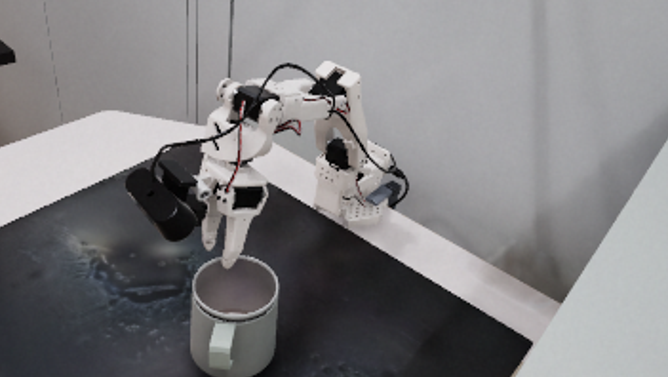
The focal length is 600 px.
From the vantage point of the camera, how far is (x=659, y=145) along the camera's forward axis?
2.375ft

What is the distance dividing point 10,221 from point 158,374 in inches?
12.38

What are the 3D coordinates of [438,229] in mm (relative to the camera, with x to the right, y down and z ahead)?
(170, 67, 982)

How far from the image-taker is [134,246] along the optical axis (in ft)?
2.52

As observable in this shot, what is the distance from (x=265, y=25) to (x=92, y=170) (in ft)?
1.24

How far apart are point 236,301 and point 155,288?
0.366ft

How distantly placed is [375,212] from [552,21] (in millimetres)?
335

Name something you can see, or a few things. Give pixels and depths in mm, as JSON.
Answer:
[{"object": "light grey cup", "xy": [250, 324], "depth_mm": 584}]

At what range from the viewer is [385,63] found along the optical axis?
92.1cm

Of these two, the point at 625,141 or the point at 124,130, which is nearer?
the point at 625,141

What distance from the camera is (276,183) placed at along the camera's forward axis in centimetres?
92.1

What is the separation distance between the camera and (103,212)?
0.81 m

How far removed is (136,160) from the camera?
91.5 centimetres

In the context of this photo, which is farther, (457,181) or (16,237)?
(457,181)

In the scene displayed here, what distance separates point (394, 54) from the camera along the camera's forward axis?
0.90 meters

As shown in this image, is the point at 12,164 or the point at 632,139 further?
the point at 12,164

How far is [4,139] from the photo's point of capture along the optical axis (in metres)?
1.94

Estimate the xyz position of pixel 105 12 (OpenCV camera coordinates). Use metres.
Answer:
(-0.491, -0.377, 1.315)
